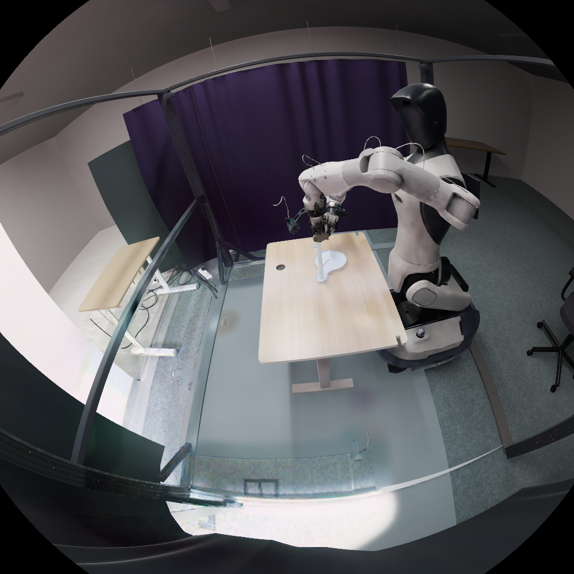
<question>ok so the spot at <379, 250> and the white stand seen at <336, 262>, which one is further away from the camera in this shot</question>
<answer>The spot at <379, 250></answer>
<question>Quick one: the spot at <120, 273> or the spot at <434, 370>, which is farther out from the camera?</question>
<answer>The spot at <120, 273></answer>
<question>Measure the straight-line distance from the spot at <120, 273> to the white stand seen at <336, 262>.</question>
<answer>1.61 m</answer>
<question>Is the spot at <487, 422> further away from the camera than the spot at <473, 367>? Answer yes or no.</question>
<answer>No</answer>
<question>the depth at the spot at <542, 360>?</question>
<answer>1.02 m</answer>
